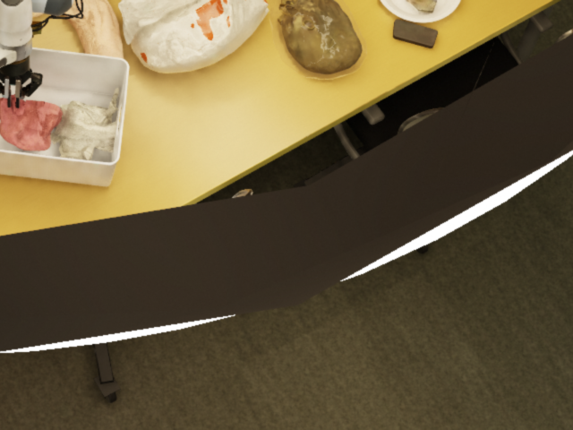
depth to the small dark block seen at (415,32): 466 cm
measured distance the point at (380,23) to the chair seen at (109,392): 123 cm
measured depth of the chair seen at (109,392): 499 cm
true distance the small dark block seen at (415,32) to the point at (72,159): 98 cm
